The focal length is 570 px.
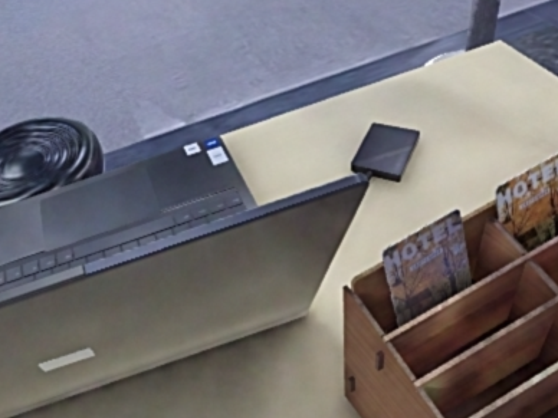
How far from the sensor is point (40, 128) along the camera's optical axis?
1.223m

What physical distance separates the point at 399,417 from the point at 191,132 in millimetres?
1533

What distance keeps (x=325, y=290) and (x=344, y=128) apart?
8.33 inches

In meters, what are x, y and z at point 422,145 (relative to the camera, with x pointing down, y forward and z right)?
(-0.067, 0.616, 0.134)

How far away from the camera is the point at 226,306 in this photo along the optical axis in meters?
0.371

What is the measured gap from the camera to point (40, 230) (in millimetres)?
549

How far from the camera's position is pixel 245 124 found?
1816mm

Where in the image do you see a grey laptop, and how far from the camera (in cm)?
(48, 335), 28.4 cm

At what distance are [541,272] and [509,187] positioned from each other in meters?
0.049

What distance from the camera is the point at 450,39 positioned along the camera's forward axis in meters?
2.027

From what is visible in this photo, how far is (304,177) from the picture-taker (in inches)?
23.49

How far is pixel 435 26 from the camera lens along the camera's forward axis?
6.854 feet

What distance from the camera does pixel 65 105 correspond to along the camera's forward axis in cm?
197.7

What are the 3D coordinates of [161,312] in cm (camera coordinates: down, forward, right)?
(5.9, 32.5, -7.1)

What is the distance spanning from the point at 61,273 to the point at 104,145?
1666 mm
